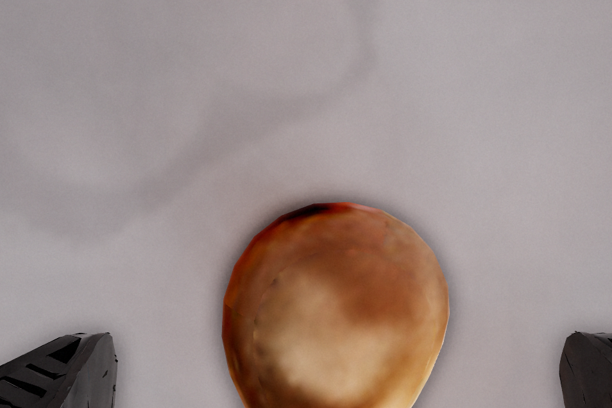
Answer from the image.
**Tell me how the hand must move, in its own frame, to be at the surface at (610, 74). (in cm)**
Looks like 4.3 cm to the right, 2.7 cm up and 2.9 cm forward.

**Before grasping the surface at (544, 179), should you move the gripper right? Return a boolean.**
true

**Sideways move to line up with the surface at (383, 203), please. (in cm)**
Looks like 0.8 cm to the right.

